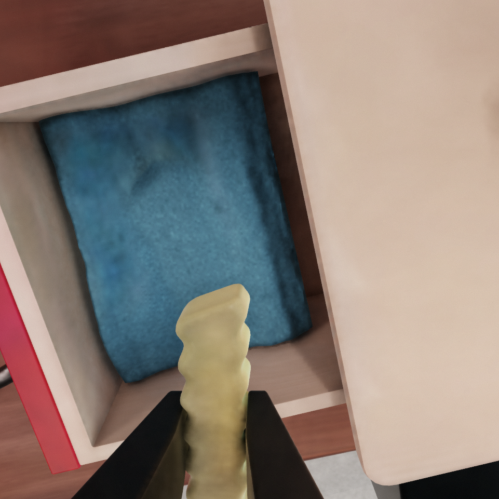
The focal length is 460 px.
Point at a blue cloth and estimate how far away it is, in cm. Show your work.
Pixel: (189, 231)
Edge pixels: (80, 251), (285, 204)
Size in pixels = sqrt((285 - 80)^2 + (251 - 204)^2) = 210 px
Real size ≈ 7.6 cm
Depth = focal length * real size / size in pixels = 460 * 7.6 / 210 = 16.6 cm
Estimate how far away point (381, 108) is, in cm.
10.8
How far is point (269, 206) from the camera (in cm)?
17.4
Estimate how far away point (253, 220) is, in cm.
17.0
